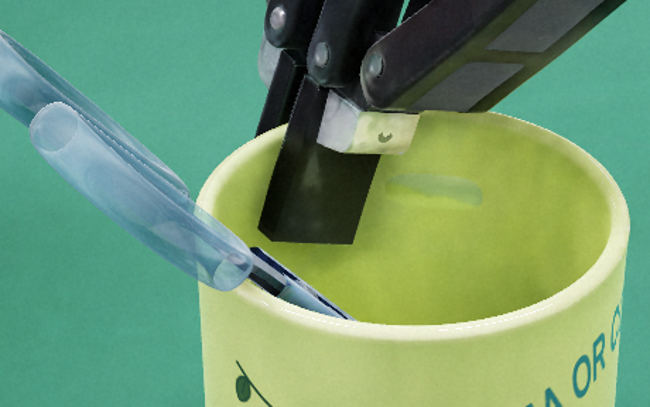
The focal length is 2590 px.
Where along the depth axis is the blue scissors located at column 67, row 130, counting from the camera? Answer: About 16.9 inches.
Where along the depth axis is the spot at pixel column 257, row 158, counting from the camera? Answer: About 21.0 inches.
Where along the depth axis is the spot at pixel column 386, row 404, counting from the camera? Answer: About 19.0 inches.
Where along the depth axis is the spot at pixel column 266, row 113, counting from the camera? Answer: About 21.3 inches.
